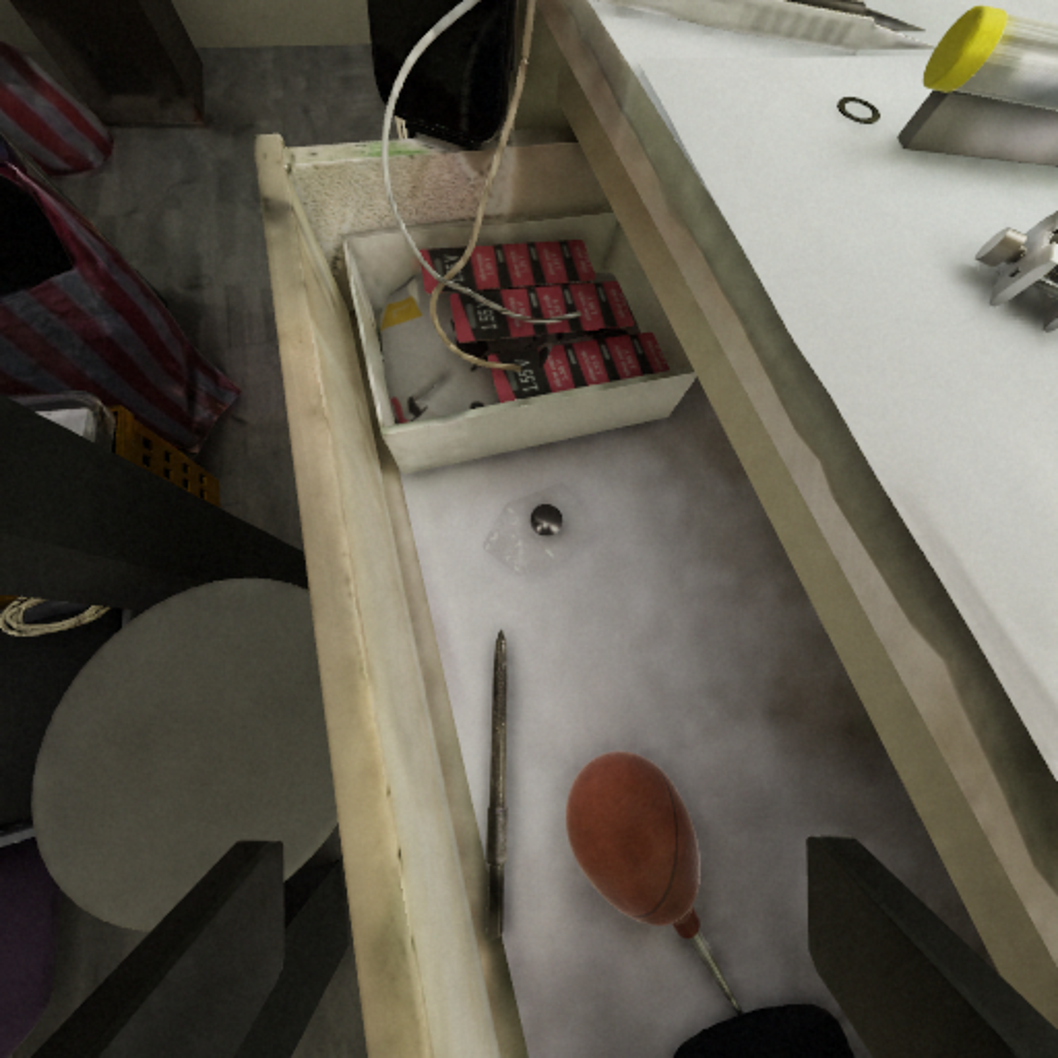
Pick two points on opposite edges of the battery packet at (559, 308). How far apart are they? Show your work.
Physical size ~ 12.8 cm
Edges: (452, 318), (625, 303)
Size in the image = sqrt((625 - 452)**2 + (318 - 303)**2) = 174 px
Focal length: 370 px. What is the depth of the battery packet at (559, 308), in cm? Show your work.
Depth = focal length * physical size / size in the image = 370 * 12.8 / 174 = 27.2 cm
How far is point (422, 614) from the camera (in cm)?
24.1
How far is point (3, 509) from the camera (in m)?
0.311
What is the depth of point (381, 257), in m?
0.280
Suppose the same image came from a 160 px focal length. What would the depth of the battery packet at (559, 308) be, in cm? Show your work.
Depth = focal length * physical size / size in the image = 160 * 12.8 / 174 = 11.8 cm
